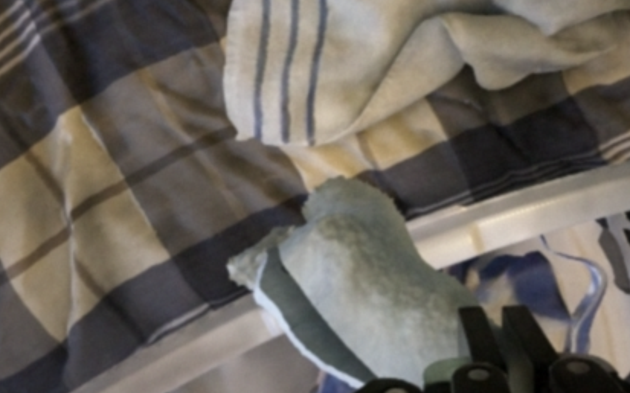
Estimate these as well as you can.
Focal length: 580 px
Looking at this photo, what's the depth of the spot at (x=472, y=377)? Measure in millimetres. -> The camera is 116 millimetres from the spot at (x=472, y=377).
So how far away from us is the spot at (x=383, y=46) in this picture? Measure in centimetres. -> Roughly 48.5 centimetres.
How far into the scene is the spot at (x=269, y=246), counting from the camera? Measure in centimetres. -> 22.3 centimetres or so.
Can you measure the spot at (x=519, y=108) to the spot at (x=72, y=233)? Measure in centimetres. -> I'd say 42.3 centimetres.
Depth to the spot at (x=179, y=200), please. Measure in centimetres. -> Close to 55.7 centimetres.
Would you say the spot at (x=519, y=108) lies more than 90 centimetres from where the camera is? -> no
